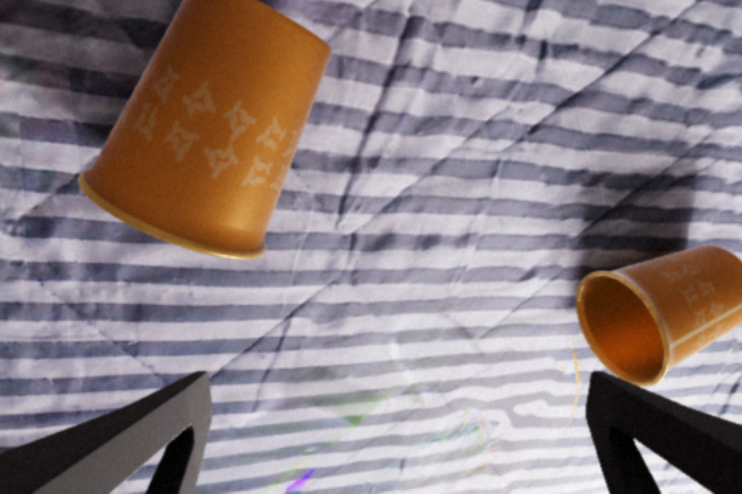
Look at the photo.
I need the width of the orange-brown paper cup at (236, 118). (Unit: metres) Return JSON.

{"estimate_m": 0.057}

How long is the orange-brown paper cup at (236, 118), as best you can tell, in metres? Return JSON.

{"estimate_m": 0.082}

